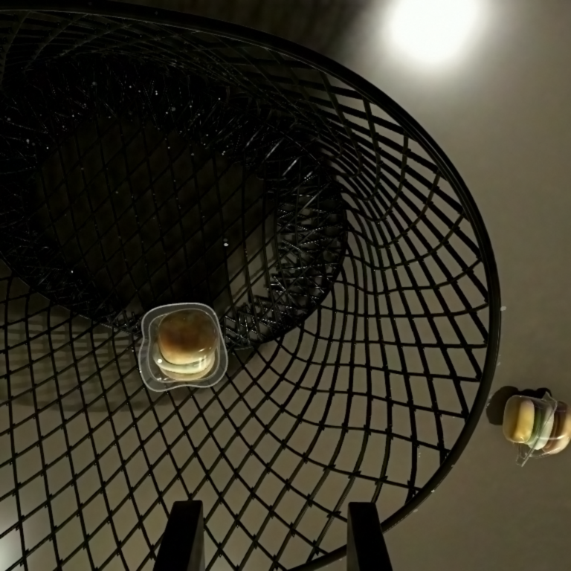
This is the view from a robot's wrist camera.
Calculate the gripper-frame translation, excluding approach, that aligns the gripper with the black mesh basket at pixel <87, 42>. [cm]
left: 5.3 cm, up: 12.8 cm
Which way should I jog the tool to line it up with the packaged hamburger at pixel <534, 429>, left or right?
right
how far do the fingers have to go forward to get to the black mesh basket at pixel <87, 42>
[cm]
3.8 cm
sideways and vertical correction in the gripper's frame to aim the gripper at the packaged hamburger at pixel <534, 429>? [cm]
right: 11.7 cm, down: 2.5 cm
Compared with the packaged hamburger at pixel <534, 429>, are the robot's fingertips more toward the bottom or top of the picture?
bottom
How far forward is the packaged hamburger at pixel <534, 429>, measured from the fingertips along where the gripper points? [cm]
12.5 cm
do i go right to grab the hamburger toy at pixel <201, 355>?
no
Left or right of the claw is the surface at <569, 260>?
right
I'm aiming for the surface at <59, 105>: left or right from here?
left
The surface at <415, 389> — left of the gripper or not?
no
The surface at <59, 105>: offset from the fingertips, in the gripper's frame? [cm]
left: 8.1 cm, up: 11.6 cm, forward: 9.3 cm
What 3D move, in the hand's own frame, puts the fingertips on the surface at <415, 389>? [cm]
right: 6.6 cm, down: 1.3 cm, forward: 14.3 cm
